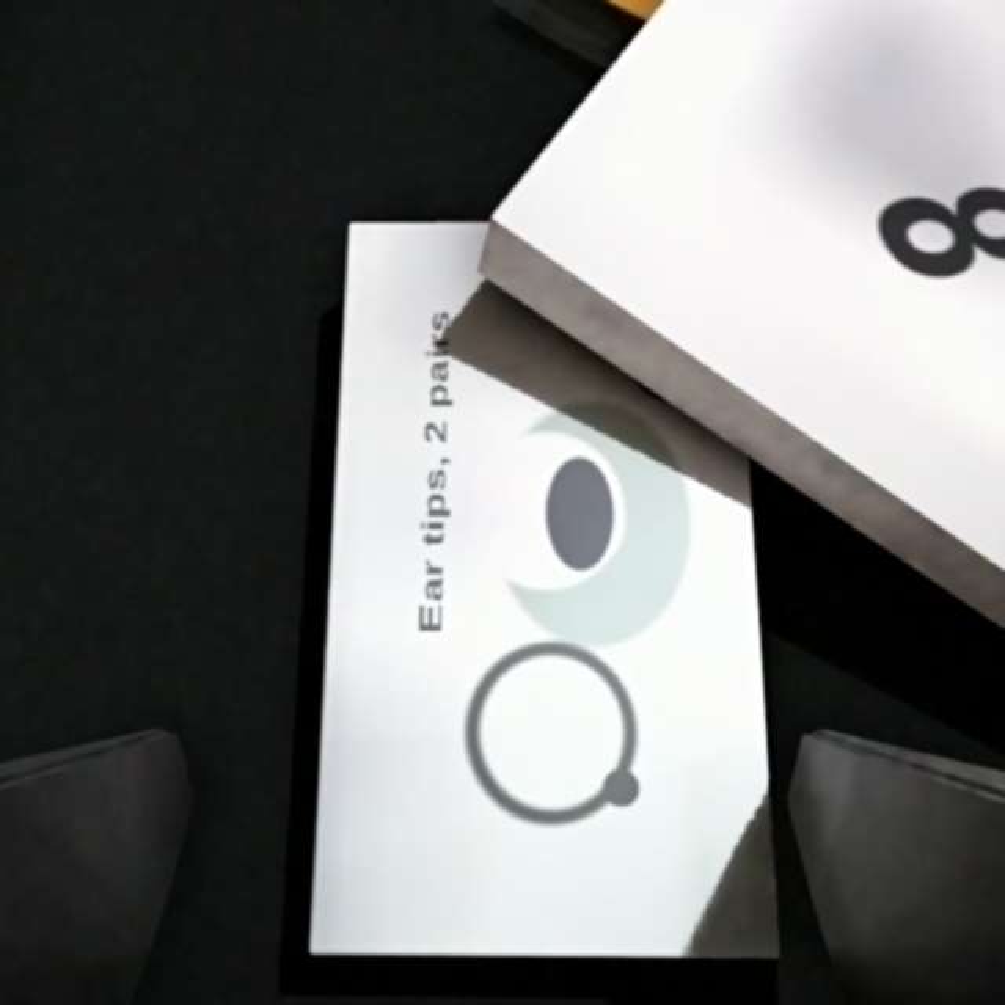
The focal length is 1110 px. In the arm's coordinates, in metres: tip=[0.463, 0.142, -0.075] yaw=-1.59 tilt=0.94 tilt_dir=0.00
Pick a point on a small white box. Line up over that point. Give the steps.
Small white box: pixel (539, 602)
Spot straight below the gripper: (493, 771)
Gap right in the picture ≈ 0.006 m
Gap up in the picture ≈ 0.017 m
Picture right, in the arm's axes = (cos(yaw), sin(yaw)) = (cos(-1.59), sin(-1.59)) = (-0.019, -1.000)
Picture up, in the arm's axes = (-sin(yaw), cos(yaw)) = (1.000, -0.019)
Move = gap right · picture right + gap up · picture up = 0.006 · (-0.019, -1.000) + 0.017 · (1.000, -0.019) = (0.017, -0.006) m
New position = tip + move = (0.463, 0.142) + (0.017, -0.006) = (0.480, 0.136) m
Distance to move = √(0.017² + (-0.006)²) = 0.018 m
Lined up before moving (within 0.02 m)? 0.018 < 0.02, so yes
